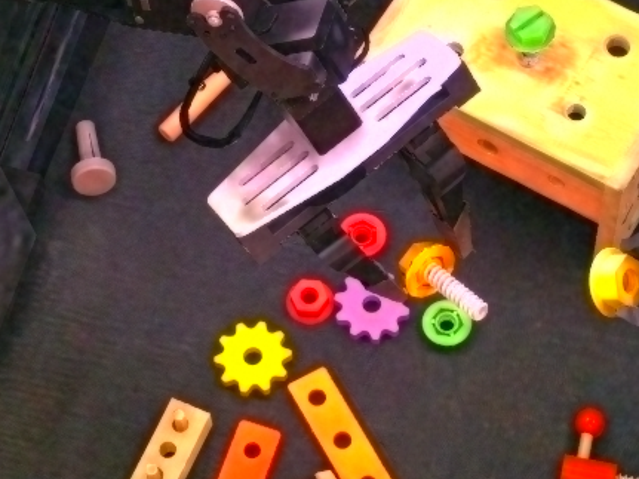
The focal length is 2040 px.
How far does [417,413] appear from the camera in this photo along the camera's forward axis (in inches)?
55.87

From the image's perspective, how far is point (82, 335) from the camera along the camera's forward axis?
1.454m

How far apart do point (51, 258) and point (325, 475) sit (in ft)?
0.864

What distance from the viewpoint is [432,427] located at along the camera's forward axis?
1414mm

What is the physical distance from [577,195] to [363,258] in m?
0.341

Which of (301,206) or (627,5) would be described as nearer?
(301,206)

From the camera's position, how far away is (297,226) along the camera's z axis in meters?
1.067

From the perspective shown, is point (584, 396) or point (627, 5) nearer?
point (584, 396)

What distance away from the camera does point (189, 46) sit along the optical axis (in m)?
1.553

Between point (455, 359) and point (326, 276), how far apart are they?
11.1cm

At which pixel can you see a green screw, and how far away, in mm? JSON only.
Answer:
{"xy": [540, 27], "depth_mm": 1344}

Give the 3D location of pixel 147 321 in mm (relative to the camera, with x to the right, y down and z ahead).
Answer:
(-123, 58, 1457)

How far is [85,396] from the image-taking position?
143.4cm

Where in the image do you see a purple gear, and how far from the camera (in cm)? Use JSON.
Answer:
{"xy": [384, 315], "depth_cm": 144.1}

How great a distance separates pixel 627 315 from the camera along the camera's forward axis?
0.992 metres

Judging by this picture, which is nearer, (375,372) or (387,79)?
(387,79)

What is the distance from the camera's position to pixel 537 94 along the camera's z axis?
4.519 ft

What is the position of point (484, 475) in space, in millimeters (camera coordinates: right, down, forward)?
(112, 160, 1398)

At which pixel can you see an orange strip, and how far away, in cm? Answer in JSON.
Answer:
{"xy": [365, 466], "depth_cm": 139.8}

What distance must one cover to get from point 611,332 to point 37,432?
0.407 meters
